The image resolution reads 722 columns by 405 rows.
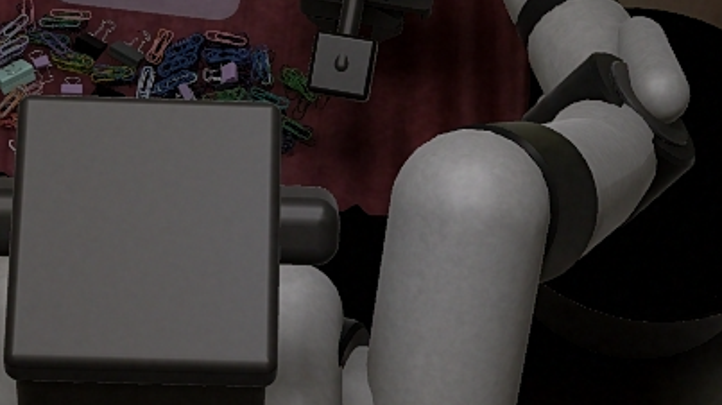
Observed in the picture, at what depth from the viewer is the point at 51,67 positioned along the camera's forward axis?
2.510 metres

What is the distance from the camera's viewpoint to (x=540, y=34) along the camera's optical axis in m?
2.174

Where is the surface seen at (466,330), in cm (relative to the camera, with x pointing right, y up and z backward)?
(5.4, -6.5, -183.2)

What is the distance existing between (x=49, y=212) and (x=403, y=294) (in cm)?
40.5

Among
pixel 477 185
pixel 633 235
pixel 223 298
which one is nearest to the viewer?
pixel 223 298

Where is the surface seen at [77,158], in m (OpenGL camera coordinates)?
(-0.116, 0.018, -1.478)

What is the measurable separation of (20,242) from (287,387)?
39.8cm

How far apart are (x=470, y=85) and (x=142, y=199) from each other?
1067mm

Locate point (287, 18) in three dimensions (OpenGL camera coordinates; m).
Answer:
(-0.052, 0.130, -2.542)

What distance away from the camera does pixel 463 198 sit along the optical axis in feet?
5.972

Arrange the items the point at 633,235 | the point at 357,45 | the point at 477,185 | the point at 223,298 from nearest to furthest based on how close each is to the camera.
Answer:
the point at 223,298, the point at 477,185, the point at 357,45, the point at 633,235

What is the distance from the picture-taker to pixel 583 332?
279.5cm

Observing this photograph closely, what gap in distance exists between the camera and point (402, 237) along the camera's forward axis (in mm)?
1839

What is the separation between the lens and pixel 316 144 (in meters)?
2.492

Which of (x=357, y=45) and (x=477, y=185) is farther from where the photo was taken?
(x=357, y=45)

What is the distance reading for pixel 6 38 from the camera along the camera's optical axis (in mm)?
2512

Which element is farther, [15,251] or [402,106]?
[402,106]

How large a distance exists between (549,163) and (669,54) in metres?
0.269

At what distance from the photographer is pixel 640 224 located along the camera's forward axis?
2779 millimetres

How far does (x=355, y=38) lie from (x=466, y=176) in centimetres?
56.9

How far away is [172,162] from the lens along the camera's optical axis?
1480 millimetres

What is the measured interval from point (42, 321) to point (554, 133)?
0.527 metres

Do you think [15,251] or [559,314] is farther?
[559,314]
